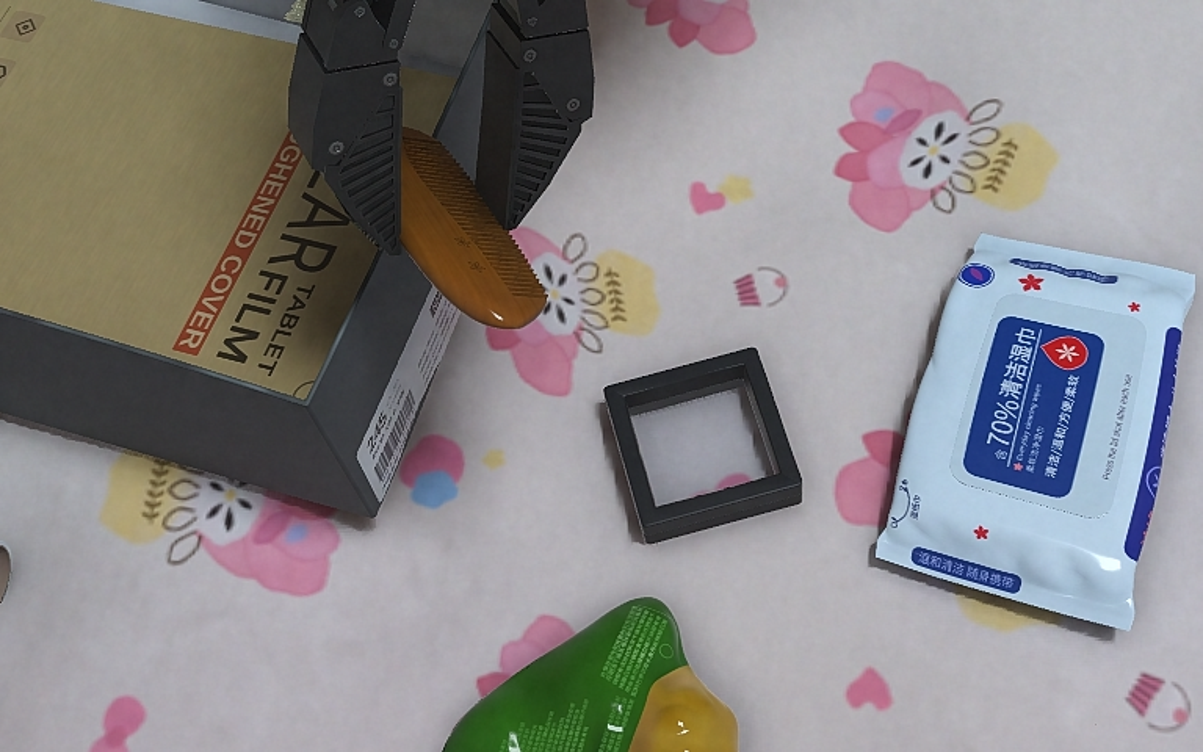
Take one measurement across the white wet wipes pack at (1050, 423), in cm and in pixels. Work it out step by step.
Physical size ≈ 10.1 cm
Endpoints: (918, 389), (1163, 453)
Size in pixels = sqrt((1163 - 918)^2 + (453 - 389)^2) = 253 px
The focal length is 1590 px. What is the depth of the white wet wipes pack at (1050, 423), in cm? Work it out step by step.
Depth = focal length * physical size / size in pixels = 1590 * 10.1 / 253 = 63.5 cm
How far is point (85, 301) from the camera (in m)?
0.68
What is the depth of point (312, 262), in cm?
68.5
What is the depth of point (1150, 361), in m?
0.66
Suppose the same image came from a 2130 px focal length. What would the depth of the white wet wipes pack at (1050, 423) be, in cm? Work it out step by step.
Depth = focal length * physical size / size in pixels = 2130 * 10.1 / 253 = 85.0 cm
